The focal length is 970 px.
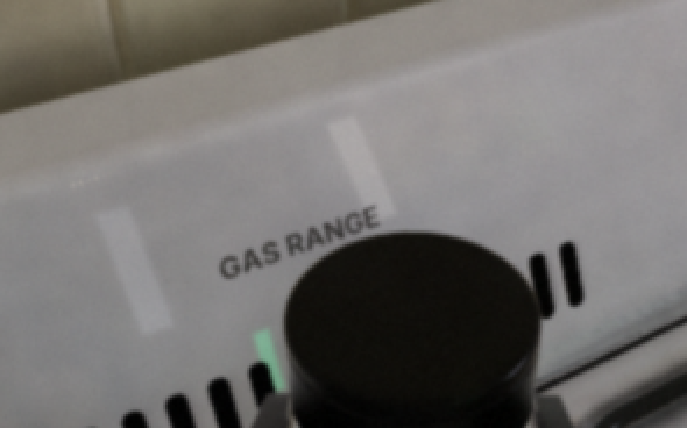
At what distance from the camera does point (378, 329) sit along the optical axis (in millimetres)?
162

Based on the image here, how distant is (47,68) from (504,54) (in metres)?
0.142

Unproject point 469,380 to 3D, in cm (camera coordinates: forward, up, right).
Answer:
(15.2, -2.6, 2.0)

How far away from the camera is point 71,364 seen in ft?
0.773

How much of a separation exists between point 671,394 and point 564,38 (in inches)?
4.50

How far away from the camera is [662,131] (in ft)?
0.961

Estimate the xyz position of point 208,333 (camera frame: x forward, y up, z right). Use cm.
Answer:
(24.7, -3.0, -3.3)

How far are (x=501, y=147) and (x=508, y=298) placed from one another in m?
0.111

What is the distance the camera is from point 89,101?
0.246 metres

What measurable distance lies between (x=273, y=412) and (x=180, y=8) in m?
0.172

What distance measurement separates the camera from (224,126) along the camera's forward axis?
24.0cm

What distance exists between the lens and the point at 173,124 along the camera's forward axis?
0.238m

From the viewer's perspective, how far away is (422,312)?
0.165 metres

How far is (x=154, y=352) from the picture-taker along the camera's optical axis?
243 mm

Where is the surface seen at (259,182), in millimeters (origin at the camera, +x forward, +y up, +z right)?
(245, 8, -21)

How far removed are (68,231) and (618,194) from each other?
15.9cm

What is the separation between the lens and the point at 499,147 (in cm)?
27.1
